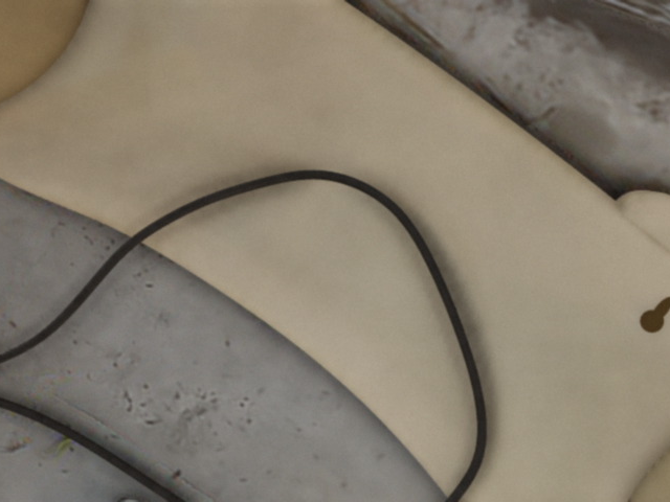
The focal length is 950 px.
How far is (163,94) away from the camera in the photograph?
443 millimetres

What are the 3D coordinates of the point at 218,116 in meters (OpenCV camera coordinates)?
(-0.054, -0.062, 0.441)

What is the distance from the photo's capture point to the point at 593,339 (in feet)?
1.397

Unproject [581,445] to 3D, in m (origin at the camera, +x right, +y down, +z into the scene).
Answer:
(0.111, 0.087, 0.431)

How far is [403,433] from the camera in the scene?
1.464 feet

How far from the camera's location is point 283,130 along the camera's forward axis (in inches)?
17.22

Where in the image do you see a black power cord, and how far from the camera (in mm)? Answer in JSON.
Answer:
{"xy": [451, 310], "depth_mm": 425}

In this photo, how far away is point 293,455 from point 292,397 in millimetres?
29

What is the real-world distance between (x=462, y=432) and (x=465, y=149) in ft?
0.426

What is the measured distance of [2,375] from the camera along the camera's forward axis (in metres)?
0.491

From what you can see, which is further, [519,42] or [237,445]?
[237,445]

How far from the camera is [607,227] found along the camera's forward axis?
421mm

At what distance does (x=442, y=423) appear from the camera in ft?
1.450

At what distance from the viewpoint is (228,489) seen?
479 mm

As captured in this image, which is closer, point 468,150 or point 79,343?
point 468,150

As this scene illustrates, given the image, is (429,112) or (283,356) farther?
(283,356)

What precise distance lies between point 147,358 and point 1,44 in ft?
0.548

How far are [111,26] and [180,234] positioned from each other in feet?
0.334
